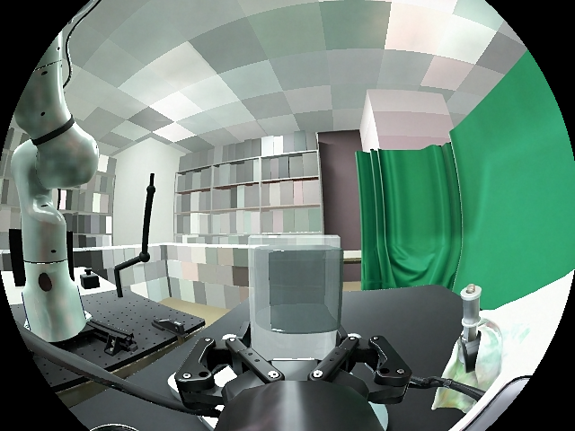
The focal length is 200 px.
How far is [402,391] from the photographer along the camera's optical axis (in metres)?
0.073

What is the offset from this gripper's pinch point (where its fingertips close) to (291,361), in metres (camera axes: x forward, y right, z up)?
(-0.077, -0.001, 0.019)

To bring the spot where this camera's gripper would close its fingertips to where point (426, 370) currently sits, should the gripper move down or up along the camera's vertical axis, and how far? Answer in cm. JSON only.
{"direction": "down", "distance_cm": 12.5}

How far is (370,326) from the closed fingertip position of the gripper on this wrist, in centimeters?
30.5

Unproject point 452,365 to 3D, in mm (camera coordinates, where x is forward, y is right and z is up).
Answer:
(85, 126, -115)

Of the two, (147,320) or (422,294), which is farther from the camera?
(422,294)

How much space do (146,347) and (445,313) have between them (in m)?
0.670

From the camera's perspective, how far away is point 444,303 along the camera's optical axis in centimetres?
40.4

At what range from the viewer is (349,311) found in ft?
1.605

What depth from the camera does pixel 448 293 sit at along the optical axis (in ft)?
1.525

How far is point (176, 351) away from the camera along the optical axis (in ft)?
0.925

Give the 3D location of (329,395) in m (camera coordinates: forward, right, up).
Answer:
(0.052, 0.015, -0.067)

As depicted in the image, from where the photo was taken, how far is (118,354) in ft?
0.684

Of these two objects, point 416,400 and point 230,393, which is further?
point 416,400

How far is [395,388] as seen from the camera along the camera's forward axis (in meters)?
0.075

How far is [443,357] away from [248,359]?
1.116ft

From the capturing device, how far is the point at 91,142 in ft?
0.743

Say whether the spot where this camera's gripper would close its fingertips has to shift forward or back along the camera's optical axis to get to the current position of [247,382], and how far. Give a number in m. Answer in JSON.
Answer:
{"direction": "back", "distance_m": 0.102}

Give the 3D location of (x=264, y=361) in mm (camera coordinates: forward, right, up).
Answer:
(101, -14, -90)

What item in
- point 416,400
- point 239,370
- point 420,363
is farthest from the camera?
point 420,363

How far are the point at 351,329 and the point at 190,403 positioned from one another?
0.398 m

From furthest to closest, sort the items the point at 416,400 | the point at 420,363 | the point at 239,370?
1. the point at 420,363
2. the point at 416,400
3. the point at 239,370

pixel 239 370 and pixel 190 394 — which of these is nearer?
pixel 190 394

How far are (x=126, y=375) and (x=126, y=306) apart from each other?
308 millimetres

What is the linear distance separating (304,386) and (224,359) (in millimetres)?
97

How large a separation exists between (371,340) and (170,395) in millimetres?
278

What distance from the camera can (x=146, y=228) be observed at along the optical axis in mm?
487
